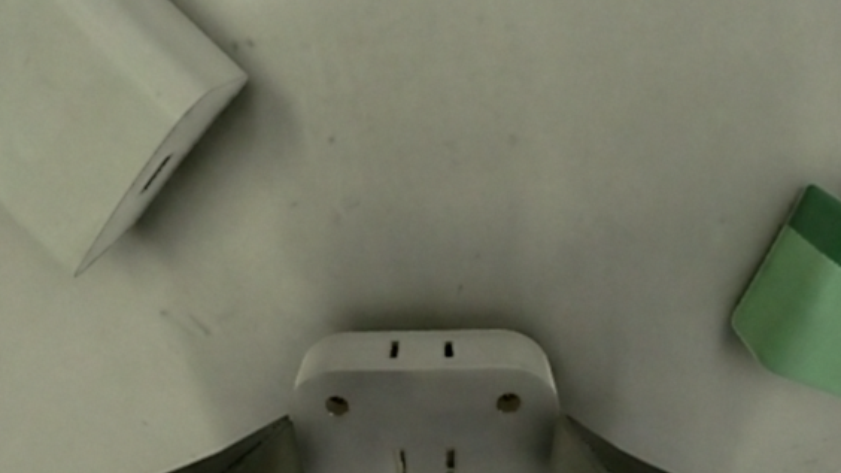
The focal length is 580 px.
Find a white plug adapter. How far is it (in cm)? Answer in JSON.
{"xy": [439, 397], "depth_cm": 13.0}
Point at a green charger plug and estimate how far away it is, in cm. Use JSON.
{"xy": [826, 291], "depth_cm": 11.5}
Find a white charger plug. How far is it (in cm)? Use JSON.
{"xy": [102, 48], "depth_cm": 7.9}
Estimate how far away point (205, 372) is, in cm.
15.4
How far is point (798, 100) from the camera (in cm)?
11.7
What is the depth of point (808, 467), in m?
0.184
